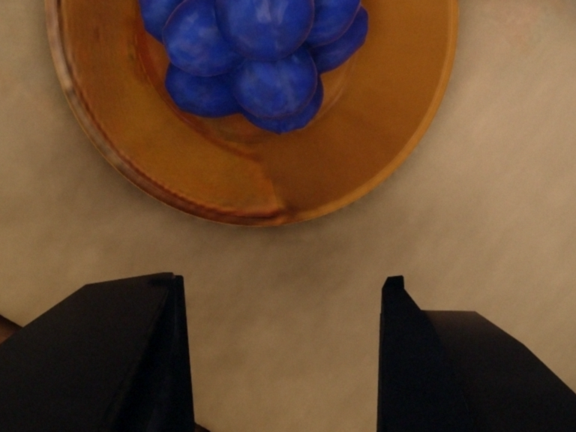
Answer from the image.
- point [552, 184] / point [495, 103] distance (centimetres): 3
- distance from camera to point [552, 184] (centimetres): 18
- distance from point [430, 151] to point [528, 193] (centimetres): 3
- point [356, 315] camera depth (centimetres): 18
- lens-to-point [404, 256] distance (centimetres): 17
- point [536, 61] depth estimate (centimetres): 17
- measured depth of point [528, 193] (centimetres): 18
